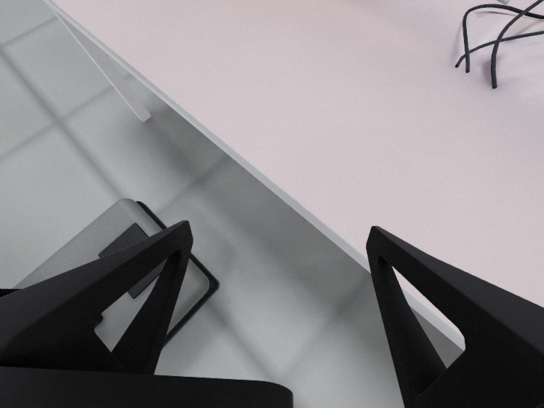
Input: distance camera the thick black cable located at <492, 60>
In cm, please.
Output: 26.8
Input: Range to the spot at <378, 376> (cm)?
Output: 78.9
Input: depth of the spot at <207, 186>
In cm, please.
Output: 105.7
Input: What's the distance from my viewpoint to the spot at <66, 69> (cm)?
Output: 134.6
Input: the depth at the spot at <530, 13> (cm)?
Output: 30.6
Input: For my depth test, please say which of the spot at <198, 221> and the spot at <154, 140> is the farther object.
Output: spot at <154, 140>
Input: Straight-line distance, the spot at <273, 196> to the spot at <154, 140> (cm)?
Output: 65.9
